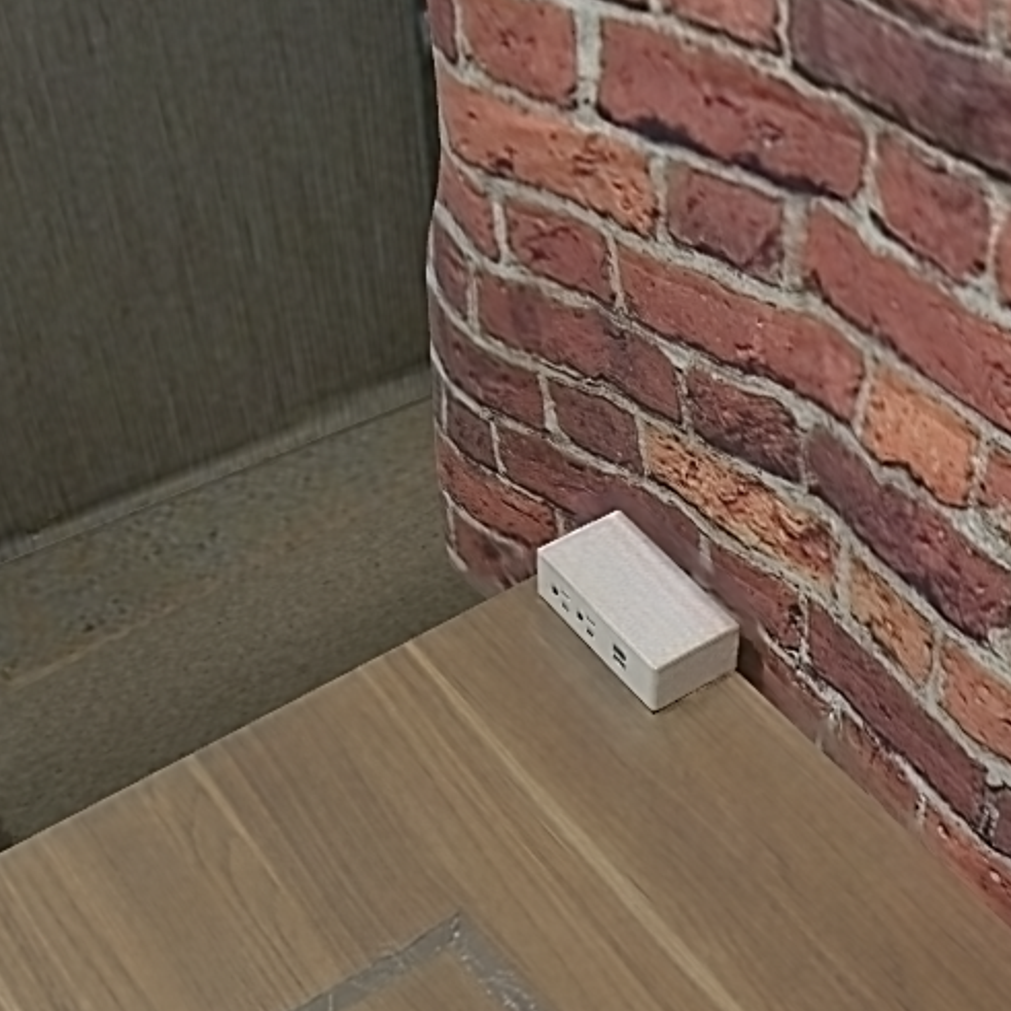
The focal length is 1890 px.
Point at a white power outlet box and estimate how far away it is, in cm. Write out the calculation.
Location: (620, 614)
Edge pixels: (564, 537), (710, 683)
Span in the image = sqrt((710 - 564)^2 + (683 - 537)^2) = 206 px
Real span ≈ 14.6 cm
Depth = focal length * real span / span in the image = 1890 * 14.6 / 206 = 134.0 cm
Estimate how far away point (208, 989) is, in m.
1.128
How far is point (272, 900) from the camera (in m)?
1.169
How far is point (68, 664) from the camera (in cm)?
246.0
